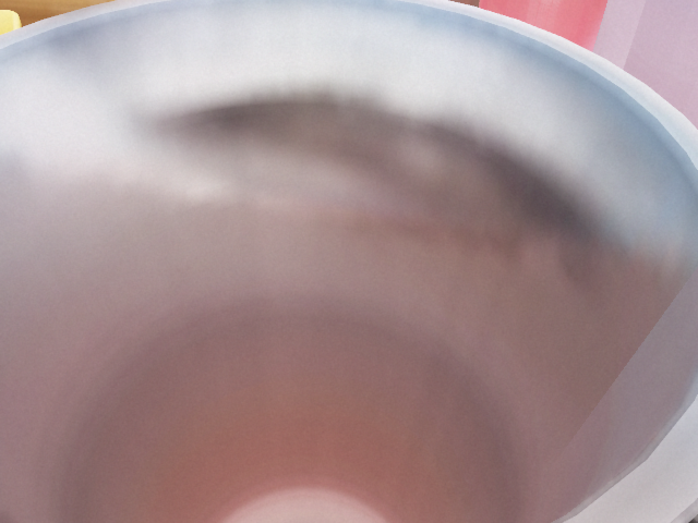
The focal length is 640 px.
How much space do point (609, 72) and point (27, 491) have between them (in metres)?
0.083

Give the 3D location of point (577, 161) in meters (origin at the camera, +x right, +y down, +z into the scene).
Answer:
(0.026, -0.012, 0.074)

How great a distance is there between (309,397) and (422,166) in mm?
63

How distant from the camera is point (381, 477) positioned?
14.5cm

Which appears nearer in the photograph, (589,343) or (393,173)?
(589,343)

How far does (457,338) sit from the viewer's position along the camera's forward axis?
4.16 inches

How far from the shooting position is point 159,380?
113mm

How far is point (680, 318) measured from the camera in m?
0.053

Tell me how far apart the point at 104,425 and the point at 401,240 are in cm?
5.6

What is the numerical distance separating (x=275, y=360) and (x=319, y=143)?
0.049 meters

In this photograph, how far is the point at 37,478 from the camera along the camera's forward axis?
0.268 feet

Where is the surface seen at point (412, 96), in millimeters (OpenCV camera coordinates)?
(9, -23, 88)

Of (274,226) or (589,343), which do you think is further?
(274,226)

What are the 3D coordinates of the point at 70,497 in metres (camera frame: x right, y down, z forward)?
(-0.040, 0.034, 0.091)

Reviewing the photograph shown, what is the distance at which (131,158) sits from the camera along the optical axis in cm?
8.9

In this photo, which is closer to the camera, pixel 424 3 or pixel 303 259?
pixel 424 3

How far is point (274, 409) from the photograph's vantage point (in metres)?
0.137

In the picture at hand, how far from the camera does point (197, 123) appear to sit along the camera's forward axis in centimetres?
9.1

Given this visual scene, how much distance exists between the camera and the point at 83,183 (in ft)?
0.278

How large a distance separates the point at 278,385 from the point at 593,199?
0.080 metres

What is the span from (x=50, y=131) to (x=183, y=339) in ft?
0.152
